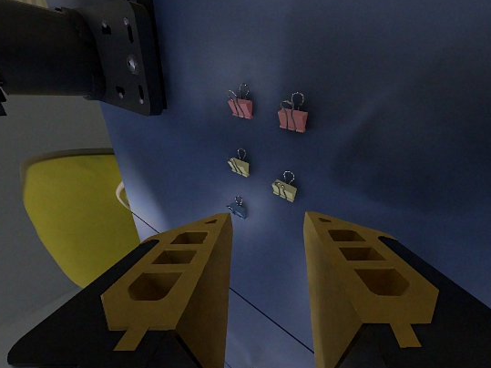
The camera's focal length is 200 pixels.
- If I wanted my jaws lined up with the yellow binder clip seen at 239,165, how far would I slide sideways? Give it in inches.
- left by 0.8 in
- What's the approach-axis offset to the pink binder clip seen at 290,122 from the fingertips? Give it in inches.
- 1.4 in
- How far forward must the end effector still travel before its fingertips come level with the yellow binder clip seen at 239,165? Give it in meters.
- 0.048 m
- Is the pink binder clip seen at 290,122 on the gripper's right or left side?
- right
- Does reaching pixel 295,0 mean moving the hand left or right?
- right
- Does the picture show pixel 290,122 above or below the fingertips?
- above
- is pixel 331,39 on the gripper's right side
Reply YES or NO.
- YES
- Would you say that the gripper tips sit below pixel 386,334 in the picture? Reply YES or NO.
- NO
